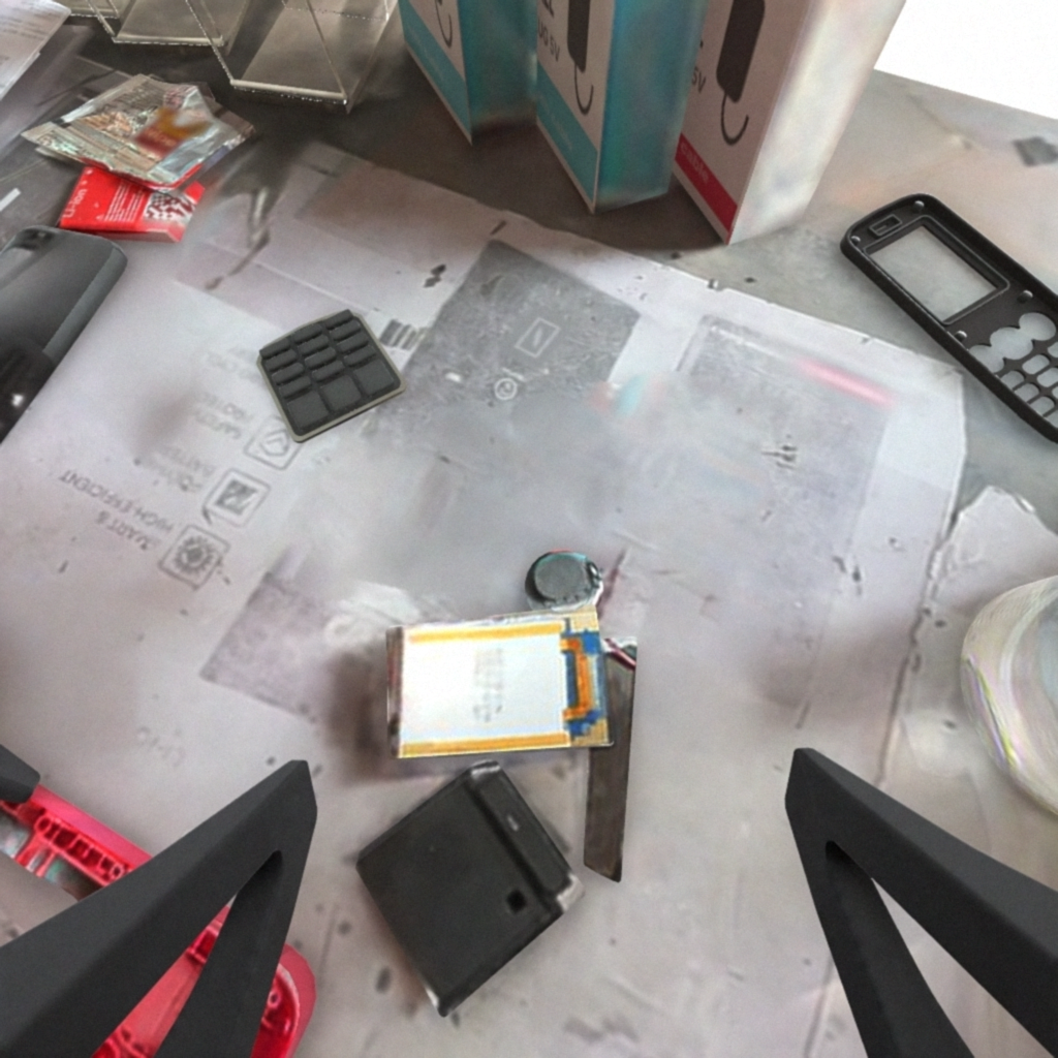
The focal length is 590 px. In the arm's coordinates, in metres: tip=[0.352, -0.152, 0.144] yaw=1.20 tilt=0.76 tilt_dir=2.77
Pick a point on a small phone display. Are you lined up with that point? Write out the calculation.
Small phone display: pixel (539, 690)
Going straight down, the gripper lands at: (544, 772)
Offset right in the picture: about -0.001 m
Offset up in the picture: about 0.022 m
Picture right, in the arm's axes = (cos(yaw), sin(yaw)) = (cos(1.20), sin(1.20)) = (0.362, 0.932)
Picture up, in the arm's axes = (-sin(yaw), cos(yaw)) = (-0.932, 0.362)
Move = offset right * picture right + offset up * picture up = -0.001 * (0.362, 0.932) + 0.022 * (-0.932, 0.362) = (-0.021, 0.007) m
Goal = tip + move = (0.352, -0.152) + (-0.021, 0.007) = (0.331, -0.145) m
Length of the move = sqrt((-0.021)^2 + 0.007^2) = 0.022 m
Lined up (within 0.02 m)? 0.022 >= 0.02, so no
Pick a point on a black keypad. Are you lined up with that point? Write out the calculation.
Black keypad: pixel (333, 347)
Going straight down, the gripper lands at: (544, 772)
Offset right in the picture: about -0.074 m
Offset up in the picture: about 0.144 m
Picture right, in the arm's axes = (cos(yaw), sin(yaw)) = (cos(1.20), sin(1.20)) = (0.362, 0.932)
Picture up, in the arm's axes = (-sin(yaw), cos(yaw)) = (-0.932, 0.362)
Move = offset right * picture right + offset up * picture up = -0.074 * (0.362, 0.932) + 0.144 * (-0.932, 0.362) = (-0.161, -0.017) m
Goal = tip + move = (0.352, -0.152) + (-0.161, -0.017) = (0.191, -0.169) m
Length of the move = sqrt((-0.161)^2 + (-0.017)^2) = 0.162 m
Lined up (within 0.02 m)? 0.162 >= 0.02, so no
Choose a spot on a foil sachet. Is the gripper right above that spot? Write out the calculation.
Foil sachet: pixel (135, 149)
Going straight down, the gripper lands at: (544, 772)
Offset right in the picture: about -0.164 m
Offset up in the picture: about 0.239 m
Picture right, in the arm's axes = (cos(yaw), sin(yaw)) = (cos(1.20), sin(1.20)) = (0.362, 0.932)
Picture up, in the arm's axes = (-sin(yaw), cos(yaw)) = (-0.932, 0.362)
Move = offset right * picture right + offset up * picture up = -0.164 * (0.362, 0.932) + 0.239 * (-0.932, 0.362) = (-0.282, -0.066) m
Goal = tip + move = (0.352, -0.152) + (-0.282, -0.066) = (0.070, -0.218) m
Length of the move = sqrt((-0.282)^2 + (-0.066)^2) = 0.290 m
Lined up (within 0.02 m)? 0.290 >= 0.02, so no
